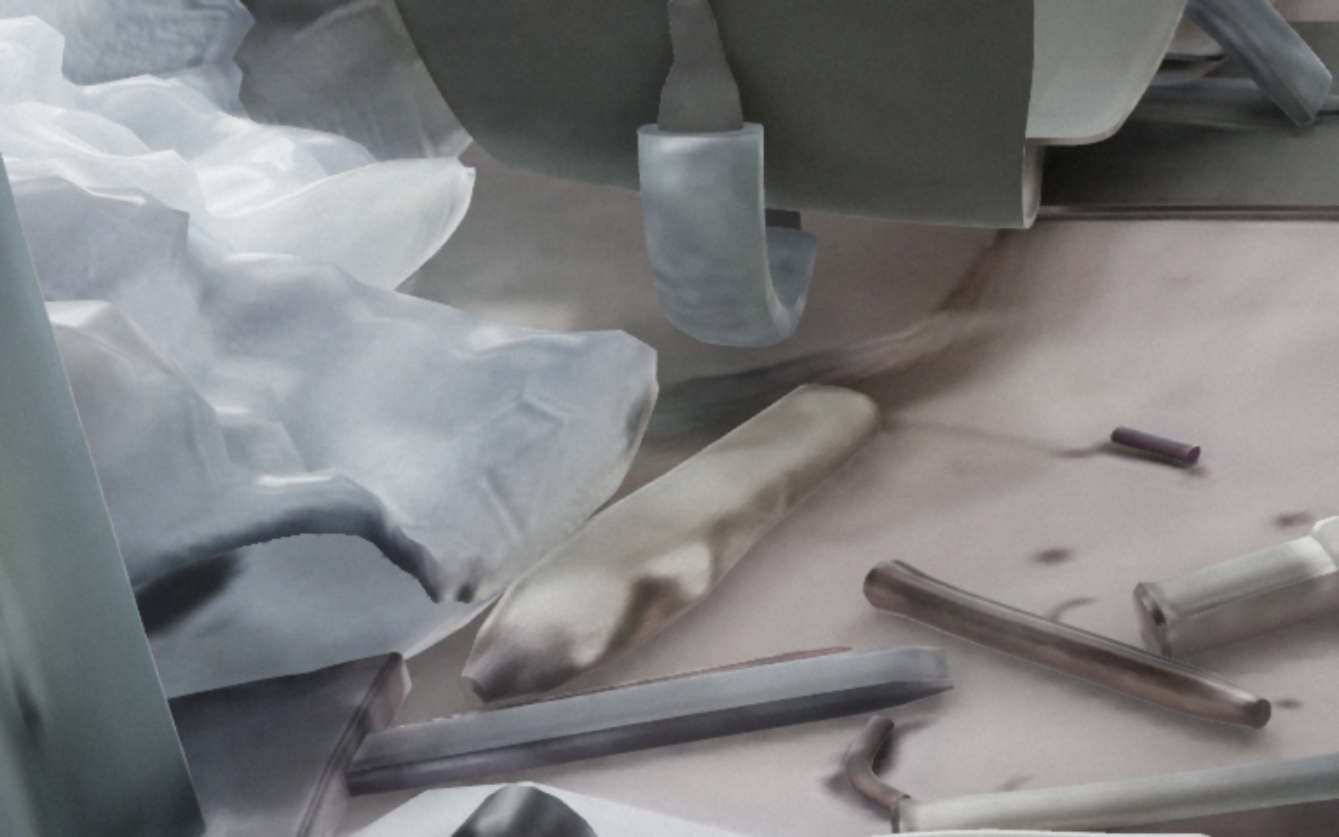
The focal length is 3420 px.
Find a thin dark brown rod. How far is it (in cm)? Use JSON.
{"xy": [1245, 710], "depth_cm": 59.0}
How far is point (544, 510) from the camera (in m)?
0.659
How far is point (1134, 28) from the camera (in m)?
0.755
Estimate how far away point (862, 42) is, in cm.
67.7
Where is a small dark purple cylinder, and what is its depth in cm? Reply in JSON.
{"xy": [1130, 440], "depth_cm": 69.7}
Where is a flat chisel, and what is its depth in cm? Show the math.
Pixel: (644, 707)
Edge pixels: (348, 766), (950, 666)
Apparent span = √((950 − 348)² + (766 − 666)²) = 610 px
Physical span ≈ 11.1 cm
Distance = focal length × physical span ÷ apparent span = 3420 × 11.1 ÷ 610 = 62.2 cm
